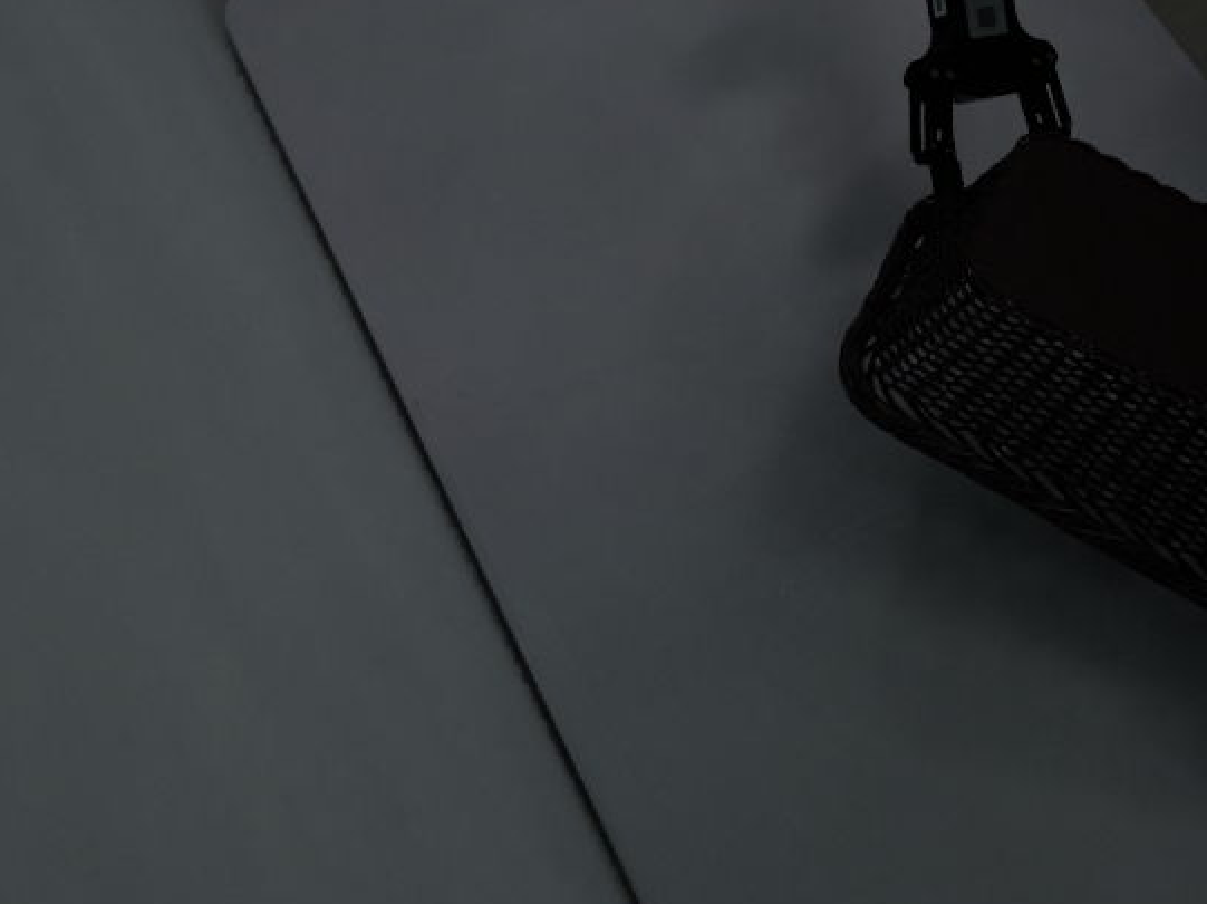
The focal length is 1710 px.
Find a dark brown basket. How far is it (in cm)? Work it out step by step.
Pixel: (1085, 233)
Edges: (1008, 497), (1178, 189)
Size in the image = sqrt((1178 - 1008)^2 + (497 - 189)^2) = 352 px
True size: about 19.5 cm
Distance = focal length * true size / size in the image = 1710 * 19.5 / 352 = 94.7 cm
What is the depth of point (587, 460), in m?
1.174
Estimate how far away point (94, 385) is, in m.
0.551
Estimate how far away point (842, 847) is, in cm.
104.6
